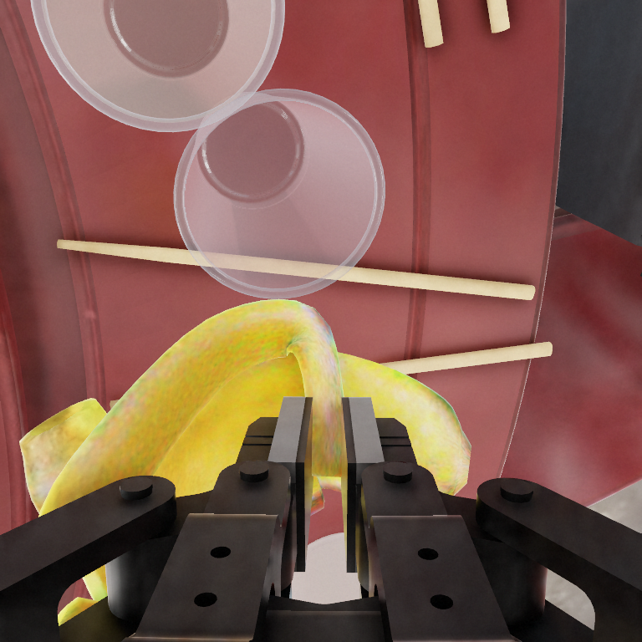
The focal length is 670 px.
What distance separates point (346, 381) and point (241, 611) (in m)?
0.113

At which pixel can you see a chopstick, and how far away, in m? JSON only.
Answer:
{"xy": [411, 281], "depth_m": 0.321}

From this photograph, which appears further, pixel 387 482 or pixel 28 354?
pixel 28 354

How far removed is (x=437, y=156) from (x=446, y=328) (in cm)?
8.7

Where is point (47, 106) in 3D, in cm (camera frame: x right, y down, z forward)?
(-10.8, -8.4, 26.5)

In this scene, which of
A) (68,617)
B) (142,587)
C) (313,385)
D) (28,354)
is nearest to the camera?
(142,587)

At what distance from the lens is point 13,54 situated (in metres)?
0.255

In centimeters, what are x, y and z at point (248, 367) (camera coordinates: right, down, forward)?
(-1.7, 1.1, 16.2)

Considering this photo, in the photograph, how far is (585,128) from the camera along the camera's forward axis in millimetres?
404

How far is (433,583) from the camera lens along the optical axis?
0.076 meters

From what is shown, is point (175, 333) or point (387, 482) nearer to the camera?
point (387, 482)

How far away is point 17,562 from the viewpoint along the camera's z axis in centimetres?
8.9

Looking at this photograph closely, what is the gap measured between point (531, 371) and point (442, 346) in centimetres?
46.2

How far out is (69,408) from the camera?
16.6 cm

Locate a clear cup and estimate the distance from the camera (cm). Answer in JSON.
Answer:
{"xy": [282, 212], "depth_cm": 28.0}

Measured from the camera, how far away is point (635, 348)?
787 millimetres

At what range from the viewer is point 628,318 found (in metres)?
0.767

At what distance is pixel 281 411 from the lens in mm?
143
